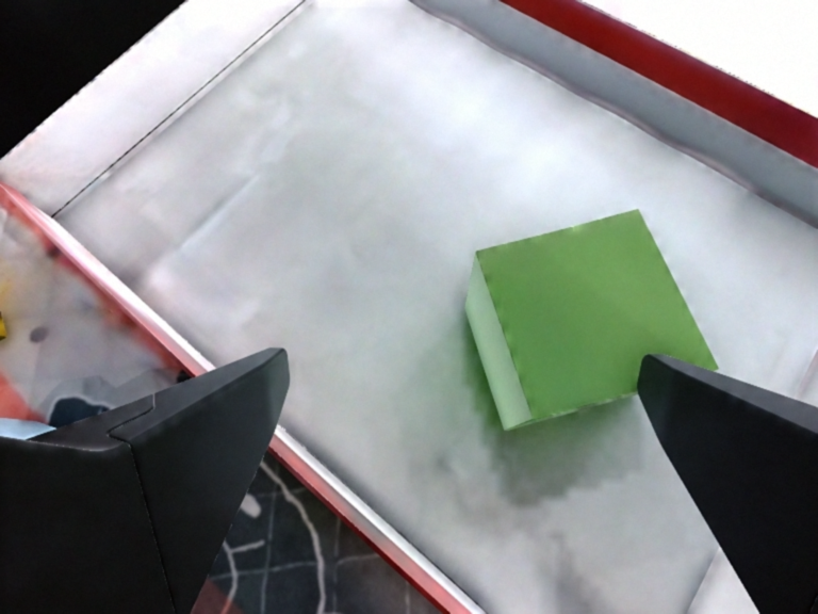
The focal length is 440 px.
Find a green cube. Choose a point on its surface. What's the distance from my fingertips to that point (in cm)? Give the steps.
Where the fingertips would meet: pixel (460, 371), depth ≈ 11.0 cm
Green cube: pixel (558, 299), depth ≈ 14.7 cm
Ahead = object depth - fingertip depth = 14.7 - 11.0 = 3.7 cm
Right of the fingertips ≈ 3.7 cm
Down from the fingertips ≈ -1.9 cm
Total distance = √(ahead² + right² + down²) = √(3.7² + 3.7² + (-1.9)²) = 5.6 cm
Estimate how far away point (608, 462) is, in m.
0.185
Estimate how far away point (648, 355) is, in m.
0.103
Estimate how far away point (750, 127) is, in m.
0.212
